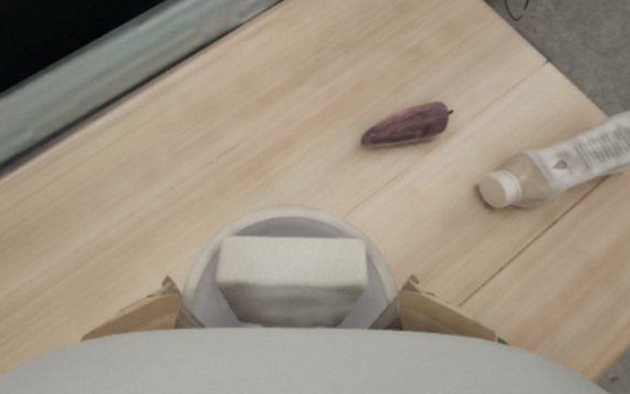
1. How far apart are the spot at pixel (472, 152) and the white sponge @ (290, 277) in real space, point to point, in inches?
14.0 inches
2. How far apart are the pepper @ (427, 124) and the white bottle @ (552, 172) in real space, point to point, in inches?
5.3 inches
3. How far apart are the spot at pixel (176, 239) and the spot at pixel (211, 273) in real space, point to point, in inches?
8.5 inches
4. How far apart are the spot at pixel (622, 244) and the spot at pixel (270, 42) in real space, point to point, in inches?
19.7 inches
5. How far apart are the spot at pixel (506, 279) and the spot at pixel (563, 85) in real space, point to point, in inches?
10.9 inches
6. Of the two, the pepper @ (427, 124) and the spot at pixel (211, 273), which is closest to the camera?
the spot at pixel (211, 273)
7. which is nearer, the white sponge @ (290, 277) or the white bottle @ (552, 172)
the white sponge
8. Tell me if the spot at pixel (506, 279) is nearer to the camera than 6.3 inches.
no
